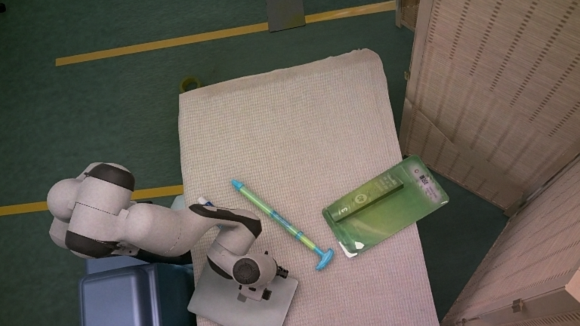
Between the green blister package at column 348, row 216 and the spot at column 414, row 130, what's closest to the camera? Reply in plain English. The green blister package at column 348, row 216 is nearer.
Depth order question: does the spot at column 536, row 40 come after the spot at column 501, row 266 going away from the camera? no
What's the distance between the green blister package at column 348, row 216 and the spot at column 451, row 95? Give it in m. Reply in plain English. Looks like 0.50 m.
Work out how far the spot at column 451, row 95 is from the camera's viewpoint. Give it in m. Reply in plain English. 1.75 m, roughly.
